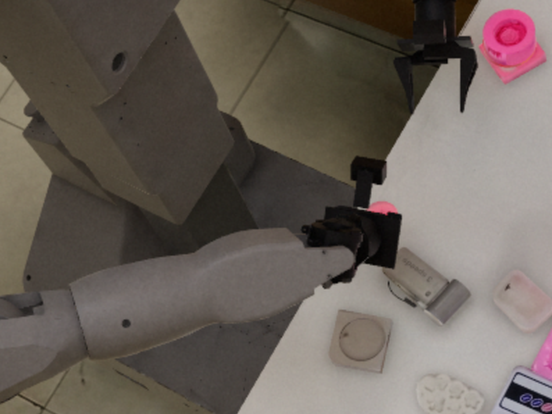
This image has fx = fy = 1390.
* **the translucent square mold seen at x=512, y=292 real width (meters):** 0.08
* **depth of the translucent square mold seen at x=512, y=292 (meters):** 1.89
